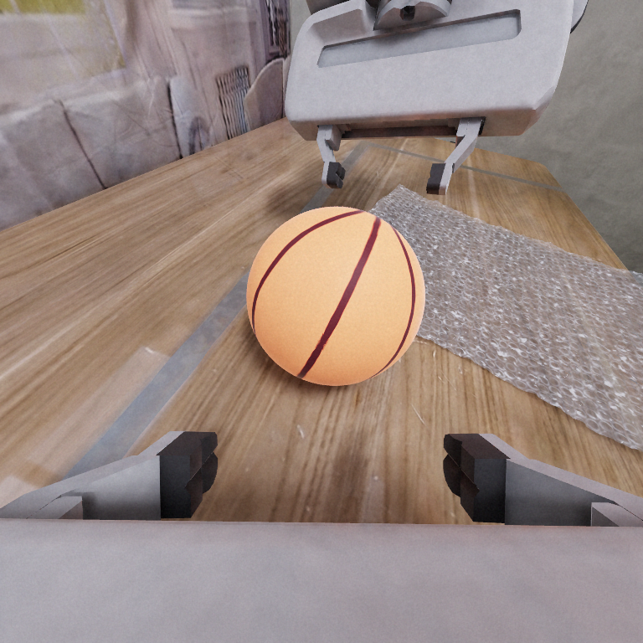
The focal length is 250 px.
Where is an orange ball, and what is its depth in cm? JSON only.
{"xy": [327, 270], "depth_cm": 11.6}
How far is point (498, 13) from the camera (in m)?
0.158
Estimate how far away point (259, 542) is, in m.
0.032
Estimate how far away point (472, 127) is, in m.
0.176
